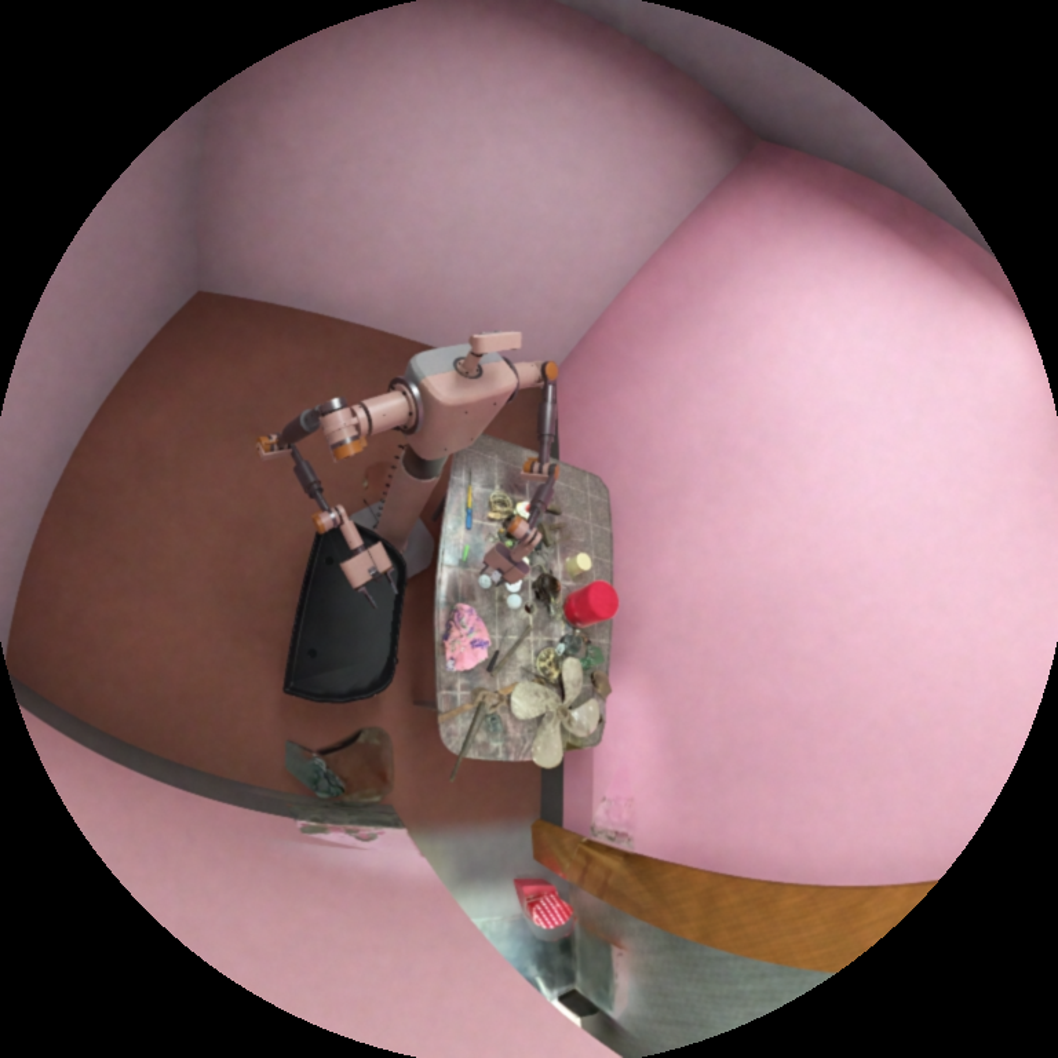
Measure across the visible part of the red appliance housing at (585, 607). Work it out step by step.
Actual span ≈ 22.8 cm
Endpoints: (566, 617), (616, 592)
Apparent span = √((616 - 566)² + (617 - 592)²) = 56 px
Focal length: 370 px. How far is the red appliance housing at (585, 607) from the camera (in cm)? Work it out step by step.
Depth = focal length · actual span / apparent span = 370 · 22.8 / 56 = 150.6 cm
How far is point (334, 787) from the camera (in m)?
1.257
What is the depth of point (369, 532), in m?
1.555
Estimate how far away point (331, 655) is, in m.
1.283
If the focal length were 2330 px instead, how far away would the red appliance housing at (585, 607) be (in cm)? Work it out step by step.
Depth = focal length · actual span / apparent span = 2330 · 22.8 / 56 = 948.6 cm
